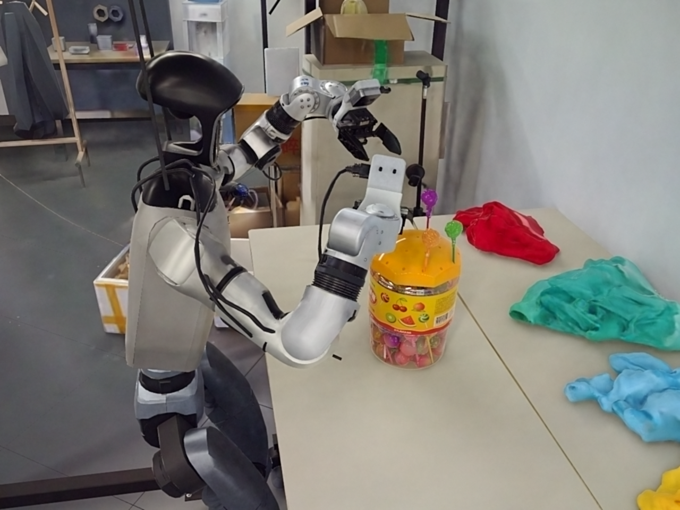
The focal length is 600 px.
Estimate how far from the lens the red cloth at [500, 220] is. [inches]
53.9
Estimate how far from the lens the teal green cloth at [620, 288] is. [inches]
44.4
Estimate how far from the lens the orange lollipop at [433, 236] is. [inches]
34.4
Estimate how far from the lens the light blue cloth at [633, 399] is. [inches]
36.0
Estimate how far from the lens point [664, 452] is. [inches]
34.5
